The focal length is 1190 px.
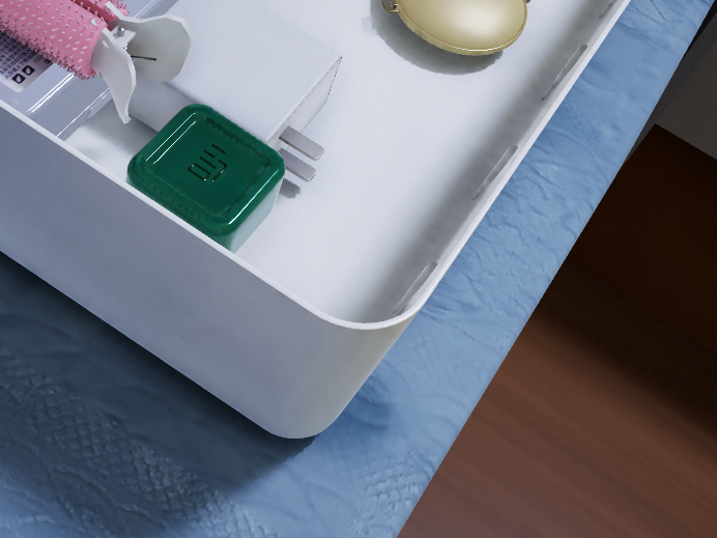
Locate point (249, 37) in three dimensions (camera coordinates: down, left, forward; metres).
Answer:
(-0.080, 0.038, 0.409)

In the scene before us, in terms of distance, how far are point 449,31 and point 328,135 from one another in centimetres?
6.6

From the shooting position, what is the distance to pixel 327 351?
0.30 metres

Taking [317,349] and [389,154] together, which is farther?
[389,154]

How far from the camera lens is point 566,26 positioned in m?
0.49

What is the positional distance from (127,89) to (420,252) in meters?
0.12

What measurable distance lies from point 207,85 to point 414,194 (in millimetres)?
86

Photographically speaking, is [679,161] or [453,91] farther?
[679,161]

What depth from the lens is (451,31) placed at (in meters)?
0.45

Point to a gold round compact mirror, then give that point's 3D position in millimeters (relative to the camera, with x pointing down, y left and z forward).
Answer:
[466,19], at (-96, -42, 456)

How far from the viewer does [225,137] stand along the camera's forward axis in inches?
14.63

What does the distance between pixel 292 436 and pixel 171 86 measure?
122 mm

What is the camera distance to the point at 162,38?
1.219 ft

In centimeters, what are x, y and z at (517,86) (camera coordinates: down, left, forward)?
(-7.2, -6.3, 46.8)

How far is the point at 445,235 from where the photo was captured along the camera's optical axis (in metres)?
0.42

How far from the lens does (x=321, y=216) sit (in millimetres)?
414

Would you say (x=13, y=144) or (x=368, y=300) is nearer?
(x=13, y=144)

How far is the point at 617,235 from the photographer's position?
48.89 inches
